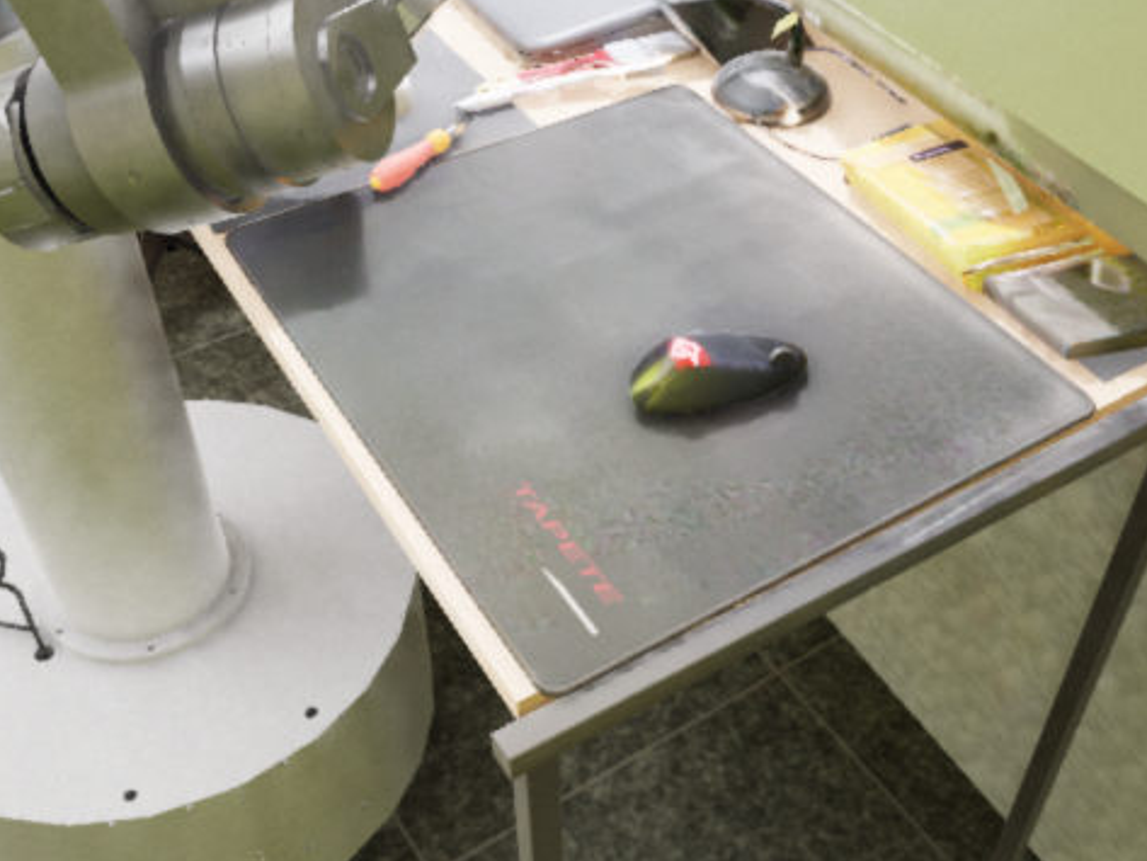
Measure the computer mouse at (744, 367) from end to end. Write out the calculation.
Physical size ≈ 11.4 cm
Opposite edges: (630, 376), (807, 363)
Size in pixels = sqrt((807 - 630)^2 + (376 - 363)^2) = 177 px
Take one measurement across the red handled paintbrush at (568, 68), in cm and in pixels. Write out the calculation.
Physical size ≈ 19.3 cm
Opposite edges: (475, 88), (693, 42)
Size in pixels = sqrt((693 - 475)^2 + (88 - 42)^2) = 223 px
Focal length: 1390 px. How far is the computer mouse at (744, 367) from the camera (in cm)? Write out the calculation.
Depth = focal length * physical size / size in pixels = 1390 * 11.4 / 177 = 89.5 cm
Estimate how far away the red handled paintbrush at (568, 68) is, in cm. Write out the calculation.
Depth = focal length * physical size / size in pixels = 1390 * 19.3 / 223 = 120.3 cm
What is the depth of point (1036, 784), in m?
1.23
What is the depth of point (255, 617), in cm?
130.1
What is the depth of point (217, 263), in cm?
97.5
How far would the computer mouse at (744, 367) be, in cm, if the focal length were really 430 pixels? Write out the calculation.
Depth = focal length * physical size / size in pixels = 430 * 11.4 / 177 = 27.7 cm
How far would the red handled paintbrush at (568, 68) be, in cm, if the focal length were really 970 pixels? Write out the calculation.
Depth = focal length * physical size / size in pixels = 970 * 19.3 / 223 = 84.0 cm
